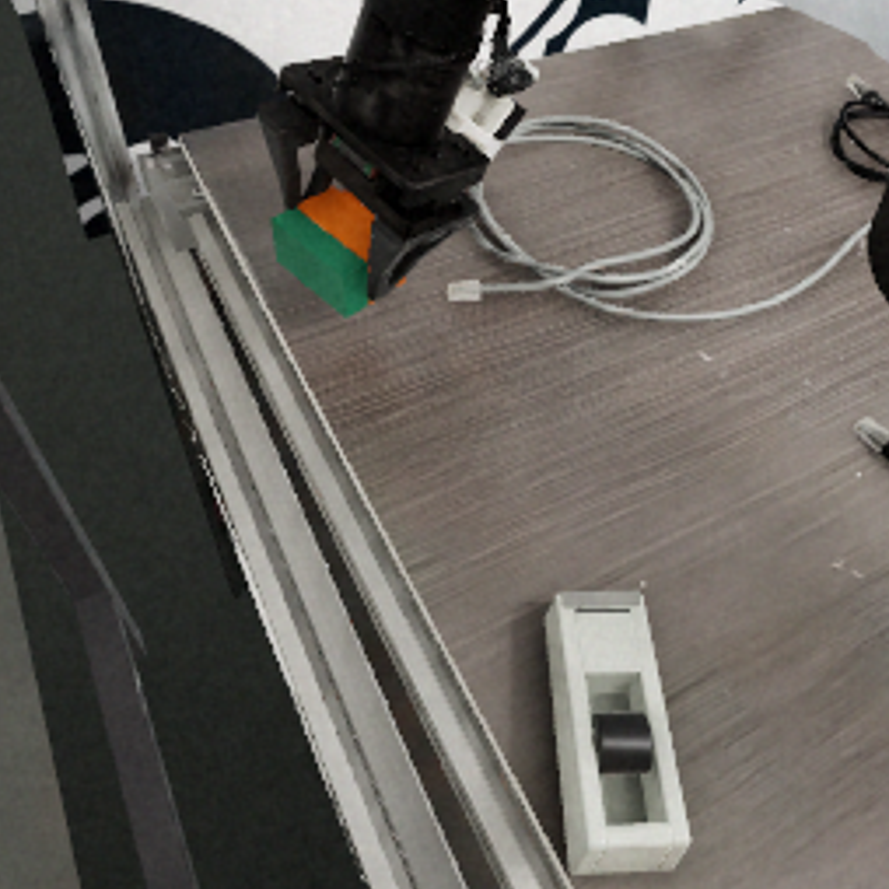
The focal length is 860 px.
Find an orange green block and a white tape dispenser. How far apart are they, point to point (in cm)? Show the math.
Orange green block: pixel (330, 281), depth ≈ 48.7 cm
White tape dispenser: pixel (617, 782), depth ≈ 38.6 cm
Gap across the image ≈ 27.7 cm
Depth gap = 48.7 − 38.6 = 10.1 cm
Total distance = √(gap across the image² + depth gap²) = √(27.7² + 10.1²) = 29.5 cm
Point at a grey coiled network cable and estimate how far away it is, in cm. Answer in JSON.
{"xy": [698, 246], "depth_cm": 61.8}
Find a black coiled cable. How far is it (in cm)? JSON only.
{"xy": [845, 117], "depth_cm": 74.7}
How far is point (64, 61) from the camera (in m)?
0.610
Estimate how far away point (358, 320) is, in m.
0.567
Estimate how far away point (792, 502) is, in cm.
50.2
